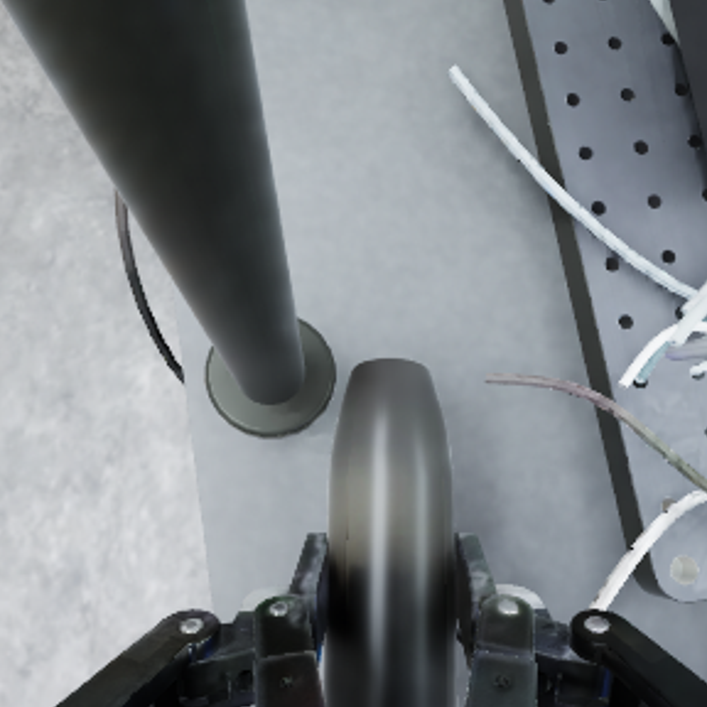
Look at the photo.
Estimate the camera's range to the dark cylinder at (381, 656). approx. 5.3 inches
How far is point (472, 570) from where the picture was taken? approx. 5.4 inches
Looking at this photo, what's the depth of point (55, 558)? approx. 40.9 inches
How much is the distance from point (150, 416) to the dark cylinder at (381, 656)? approx. 42.2 inches
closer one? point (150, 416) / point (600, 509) point (600, 509)
